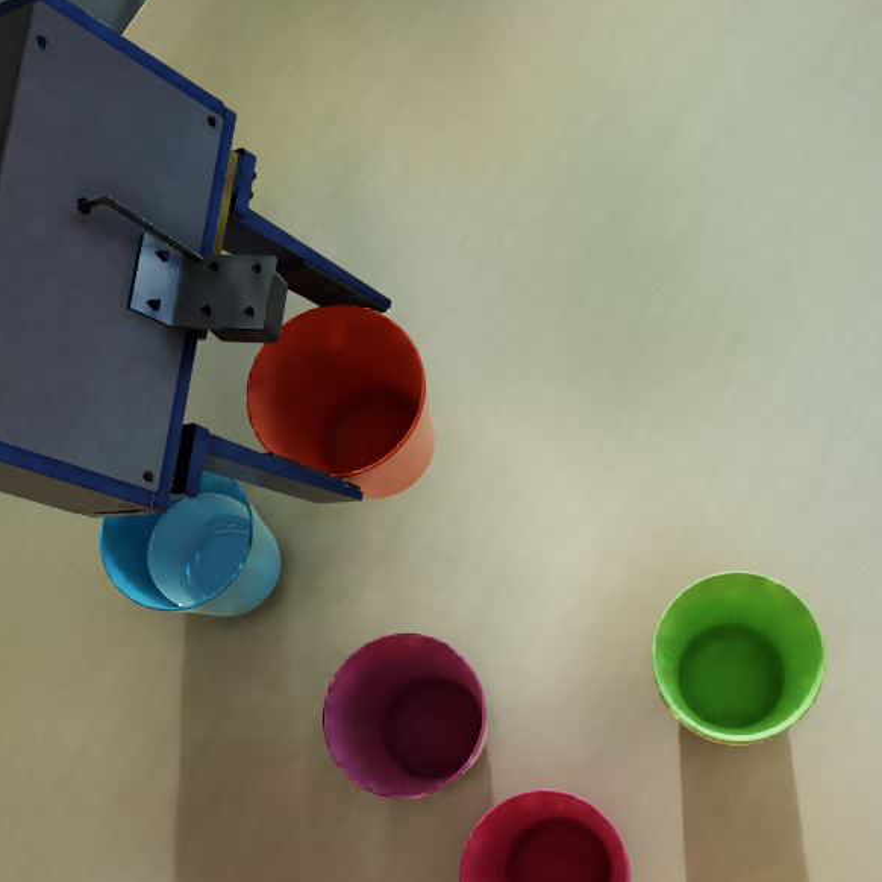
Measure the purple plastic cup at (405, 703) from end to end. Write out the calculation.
True size: about 7.7 cm
Edges: (405, 633), (405, 798)
Size in pixels = 798 - 633 = 165 px
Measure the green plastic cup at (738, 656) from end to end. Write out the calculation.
True size: about 7.8 cm
Edges: (651, 656), (825, 656)
Size in pixels = 825 - 651 = 174 px
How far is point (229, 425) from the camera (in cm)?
72.7
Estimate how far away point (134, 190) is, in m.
0.435
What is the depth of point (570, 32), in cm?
76.1
